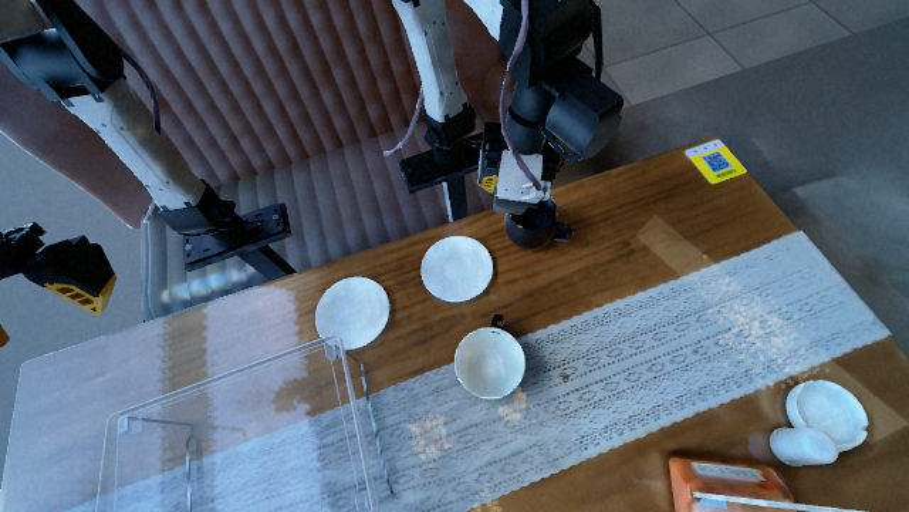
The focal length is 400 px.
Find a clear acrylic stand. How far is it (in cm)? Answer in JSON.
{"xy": [264, 407], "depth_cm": 51.5}
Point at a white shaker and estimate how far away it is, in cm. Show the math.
Position in the image: (813, 447)
Edges: (804, 428), (804, 465)
Span in pixels = 465 - 428 = 37 px
Physical span ≈ 4.9 cm
Depth = focal length * physical span / span in pixels = 400 * 4.9 / 37 = 53.0 cm
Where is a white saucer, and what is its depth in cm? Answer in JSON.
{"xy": [345, 312], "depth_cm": 71.1}
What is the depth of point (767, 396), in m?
0.597
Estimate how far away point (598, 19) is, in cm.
40.3
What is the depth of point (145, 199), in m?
1.287
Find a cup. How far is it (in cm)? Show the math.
Position in the image: (476, 359)
Edges: (469, 334), (513, 390)
Span in pixels = sqrt((513 - 469)^2 + (390 - 334)^2) = 71 px
Physical span ≈ 10.4 cm
Depth = focal length * physical span / span in pixels = 400 * 10.4 / 71 = 58.6 cm
